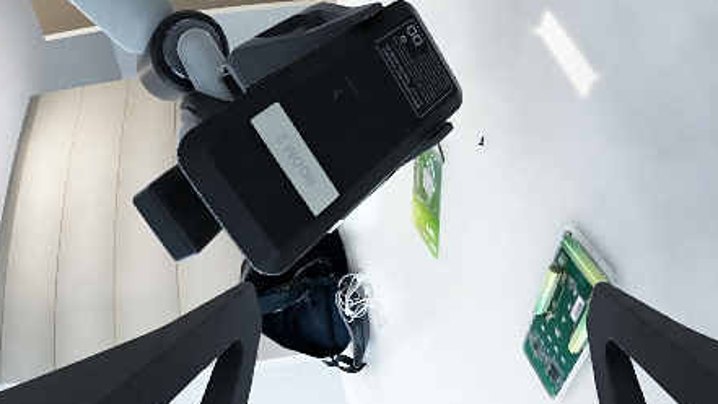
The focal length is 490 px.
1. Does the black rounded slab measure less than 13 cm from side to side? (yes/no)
Yes
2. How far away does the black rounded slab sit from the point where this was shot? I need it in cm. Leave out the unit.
15.4
